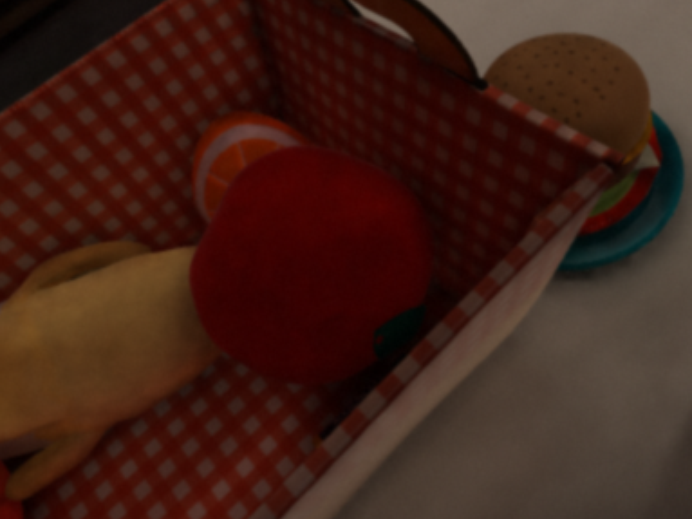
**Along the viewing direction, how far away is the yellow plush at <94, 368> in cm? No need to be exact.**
23 centimeters

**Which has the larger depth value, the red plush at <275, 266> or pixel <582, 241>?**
Pixel <582, 241>

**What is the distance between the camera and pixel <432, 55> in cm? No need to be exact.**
19 centimeters

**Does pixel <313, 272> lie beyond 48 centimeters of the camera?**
Nope

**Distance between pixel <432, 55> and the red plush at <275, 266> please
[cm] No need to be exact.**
8 centimeters

